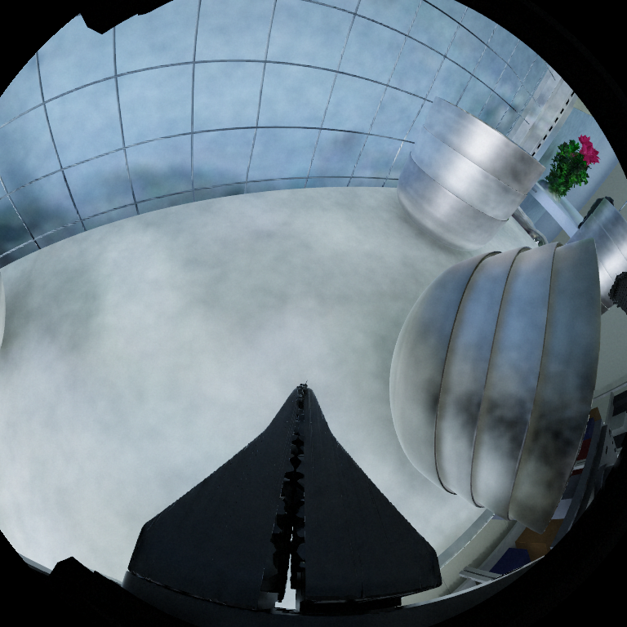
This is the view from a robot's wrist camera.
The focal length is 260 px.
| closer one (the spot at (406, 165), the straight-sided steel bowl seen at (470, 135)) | The straight-sided steel bowl seen at (470, 135) |
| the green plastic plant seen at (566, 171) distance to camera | 32.9 cm |
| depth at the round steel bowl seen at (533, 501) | 4.2 cm |
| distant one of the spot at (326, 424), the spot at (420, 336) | The spot at (420, 336) |
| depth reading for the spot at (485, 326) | 6.8 cm |
